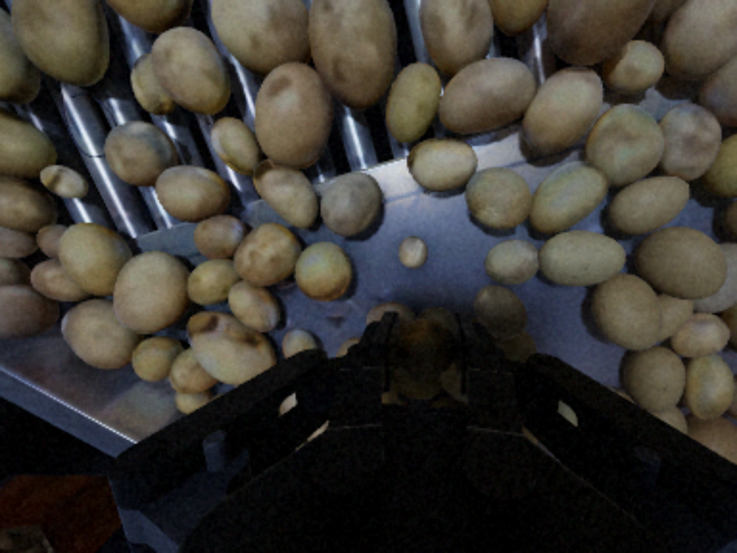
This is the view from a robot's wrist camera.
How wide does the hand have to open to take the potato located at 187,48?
3.9cm
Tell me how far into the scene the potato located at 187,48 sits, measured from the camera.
16.8cm
